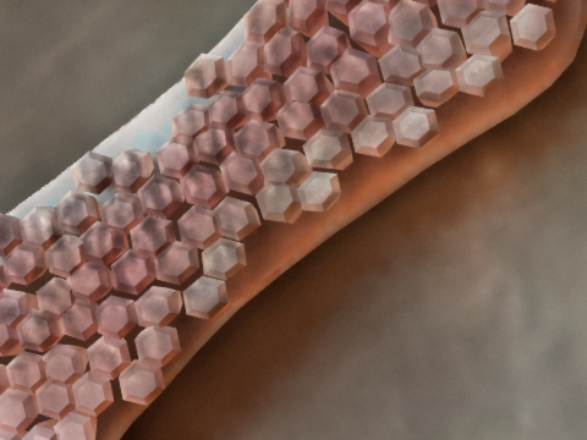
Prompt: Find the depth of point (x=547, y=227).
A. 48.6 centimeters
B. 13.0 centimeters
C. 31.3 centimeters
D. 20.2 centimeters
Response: A. 48.6 centimeters

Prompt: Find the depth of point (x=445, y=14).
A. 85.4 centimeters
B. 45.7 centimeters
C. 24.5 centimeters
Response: B. 45.7 centimeters

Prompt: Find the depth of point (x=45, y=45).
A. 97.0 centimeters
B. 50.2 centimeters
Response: B. 50.2 centimeters

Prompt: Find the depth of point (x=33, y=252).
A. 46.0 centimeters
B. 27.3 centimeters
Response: A. 46.0 centimeters

